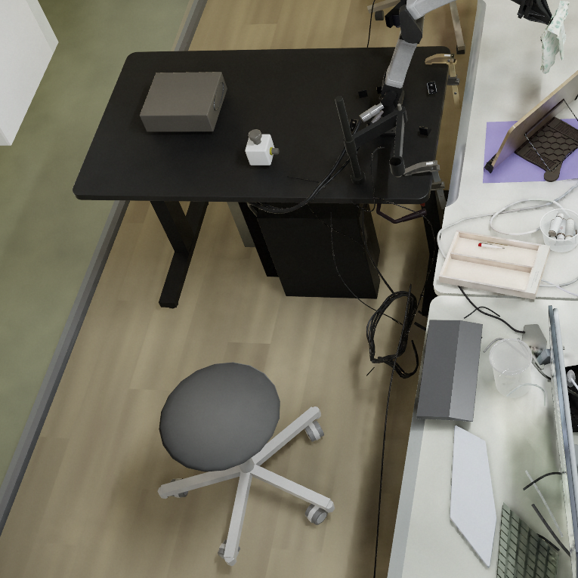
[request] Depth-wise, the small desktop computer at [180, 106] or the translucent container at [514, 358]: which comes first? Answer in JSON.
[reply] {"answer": "translucent container"}
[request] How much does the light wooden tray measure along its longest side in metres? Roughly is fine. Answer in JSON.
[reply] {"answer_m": 0.3}
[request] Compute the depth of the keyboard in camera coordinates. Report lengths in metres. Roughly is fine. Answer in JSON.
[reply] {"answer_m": 2.6}
